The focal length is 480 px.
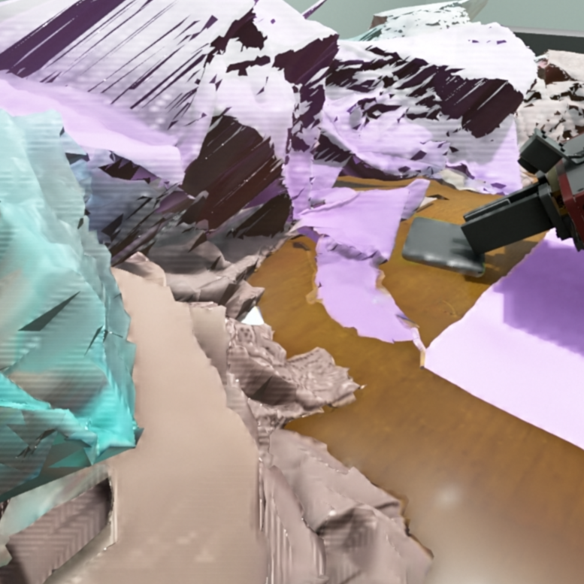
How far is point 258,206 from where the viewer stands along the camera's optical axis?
0.389 metres

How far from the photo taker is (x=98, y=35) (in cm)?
26.9

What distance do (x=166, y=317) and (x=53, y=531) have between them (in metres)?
0.070

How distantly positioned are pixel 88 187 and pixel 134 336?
70mm

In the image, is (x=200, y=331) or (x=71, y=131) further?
(x=71, y=131)

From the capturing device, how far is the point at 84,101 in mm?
264

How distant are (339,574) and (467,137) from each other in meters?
0.561

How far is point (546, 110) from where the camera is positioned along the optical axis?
2.150 feet

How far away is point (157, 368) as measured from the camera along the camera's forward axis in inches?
5.76

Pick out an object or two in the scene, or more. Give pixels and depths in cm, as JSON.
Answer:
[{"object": "black phone", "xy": [451, 240], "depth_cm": 42.6}, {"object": "purple fabric scrap", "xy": [348, 240], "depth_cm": 39.5}]

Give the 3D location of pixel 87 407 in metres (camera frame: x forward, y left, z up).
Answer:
(0.113, 0.049, -0.027)

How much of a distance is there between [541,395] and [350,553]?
0.505 ft

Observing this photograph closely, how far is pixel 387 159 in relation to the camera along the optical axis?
543 millimetres

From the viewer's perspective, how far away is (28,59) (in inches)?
10.94

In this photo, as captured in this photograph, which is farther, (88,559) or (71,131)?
(71,131)

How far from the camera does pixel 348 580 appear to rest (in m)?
0.176

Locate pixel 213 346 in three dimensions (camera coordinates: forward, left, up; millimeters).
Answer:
(171, 28, -19)
